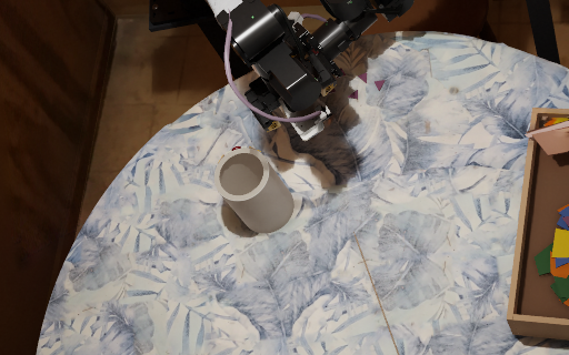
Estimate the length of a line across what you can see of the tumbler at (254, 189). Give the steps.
Physical span: about 9.4 cm
Opposite edges: (231, 207), (276, 173)
Span in the image = sqrt((276 - 231)^2 + (207 - 173)^2) = 56 px
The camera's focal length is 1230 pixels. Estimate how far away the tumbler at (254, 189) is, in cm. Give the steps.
Depth = focal length * physical span / span in the image = 1230 * 9.4 / 56 = 206.5 cm
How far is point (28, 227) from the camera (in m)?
2.928
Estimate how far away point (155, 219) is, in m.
2.210
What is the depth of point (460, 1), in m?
2.553
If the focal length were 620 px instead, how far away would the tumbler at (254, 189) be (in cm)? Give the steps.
Depth = focal length * physical span / span in the image = 620 * 9.4 / 56 = 104.1 cm
